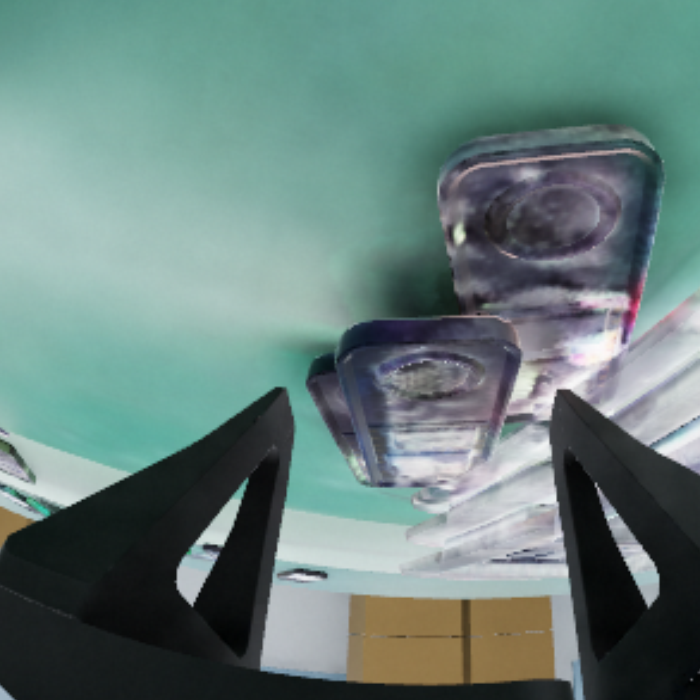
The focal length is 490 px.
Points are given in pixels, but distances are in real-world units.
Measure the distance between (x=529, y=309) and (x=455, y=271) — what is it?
0.083ft

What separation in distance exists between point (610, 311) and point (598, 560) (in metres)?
0.06

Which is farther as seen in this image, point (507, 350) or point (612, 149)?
point (507, 350)

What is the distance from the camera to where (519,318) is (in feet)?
0.39

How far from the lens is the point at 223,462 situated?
8.2 cm

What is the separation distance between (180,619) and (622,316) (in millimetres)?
120

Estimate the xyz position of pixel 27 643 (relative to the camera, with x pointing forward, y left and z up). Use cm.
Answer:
(4.1, 3.8, -3.5)

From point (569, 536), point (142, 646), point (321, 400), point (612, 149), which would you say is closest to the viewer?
point (142, 646)

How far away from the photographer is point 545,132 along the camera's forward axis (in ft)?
0.25

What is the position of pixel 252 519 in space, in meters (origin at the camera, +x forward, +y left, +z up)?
(0.103, 0.022, -0.038)

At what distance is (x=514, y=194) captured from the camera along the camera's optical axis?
0.09 metres

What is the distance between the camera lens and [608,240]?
93 mm

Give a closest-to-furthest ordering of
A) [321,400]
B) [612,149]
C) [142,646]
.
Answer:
[142,646] < [612,149] < [321,400]

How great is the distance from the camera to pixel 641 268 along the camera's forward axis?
96mm

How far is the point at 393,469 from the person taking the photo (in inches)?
7.19

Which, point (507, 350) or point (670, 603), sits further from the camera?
point (507, 350)

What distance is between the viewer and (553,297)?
110mm

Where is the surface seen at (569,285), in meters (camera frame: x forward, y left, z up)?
(0.106, -0.052, 0.015)

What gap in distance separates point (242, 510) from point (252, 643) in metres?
0.03

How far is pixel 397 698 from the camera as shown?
1.45 inches

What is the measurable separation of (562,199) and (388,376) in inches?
2.43

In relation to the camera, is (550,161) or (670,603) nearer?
(670,603)

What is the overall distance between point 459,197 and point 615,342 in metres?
0.07
